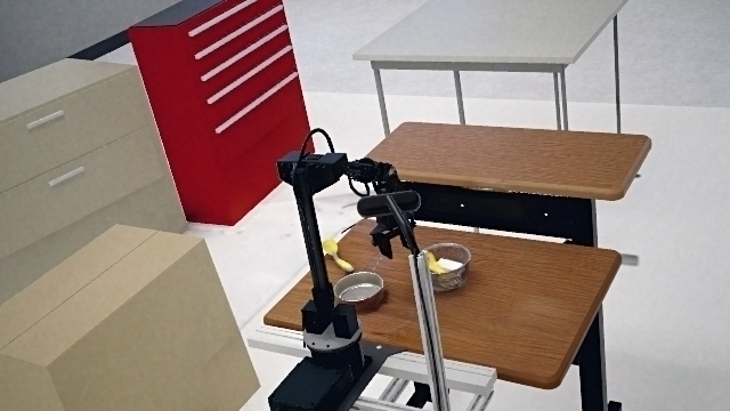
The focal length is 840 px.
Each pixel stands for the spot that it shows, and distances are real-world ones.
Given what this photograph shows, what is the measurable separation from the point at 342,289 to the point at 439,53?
1185mm

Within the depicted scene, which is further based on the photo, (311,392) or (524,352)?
(524,352)

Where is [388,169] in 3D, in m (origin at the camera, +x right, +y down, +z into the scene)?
(0.043, -0.065, 1.529)

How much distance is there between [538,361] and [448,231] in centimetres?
49.1

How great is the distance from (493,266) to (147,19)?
6.429 feet

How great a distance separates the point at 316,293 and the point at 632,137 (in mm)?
839

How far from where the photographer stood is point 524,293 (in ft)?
5.241

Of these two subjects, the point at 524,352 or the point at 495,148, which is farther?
the point at 495,148

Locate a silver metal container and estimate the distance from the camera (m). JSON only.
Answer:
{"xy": [364, 293], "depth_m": 1.688}

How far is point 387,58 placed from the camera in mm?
2736

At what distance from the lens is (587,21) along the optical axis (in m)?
2.677

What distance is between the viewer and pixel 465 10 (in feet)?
9.902

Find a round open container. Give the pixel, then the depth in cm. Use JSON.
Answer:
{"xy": [449, 254], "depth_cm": 170.5}

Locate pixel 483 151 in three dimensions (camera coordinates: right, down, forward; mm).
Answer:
(263, -121, 1871)

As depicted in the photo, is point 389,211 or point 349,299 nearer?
point 389,211

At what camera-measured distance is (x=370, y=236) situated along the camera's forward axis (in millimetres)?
1890

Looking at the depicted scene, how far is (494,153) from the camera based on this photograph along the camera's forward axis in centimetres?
185.1

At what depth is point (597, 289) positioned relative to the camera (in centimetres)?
157.0

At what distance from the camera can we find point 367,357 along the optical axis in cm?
144.4
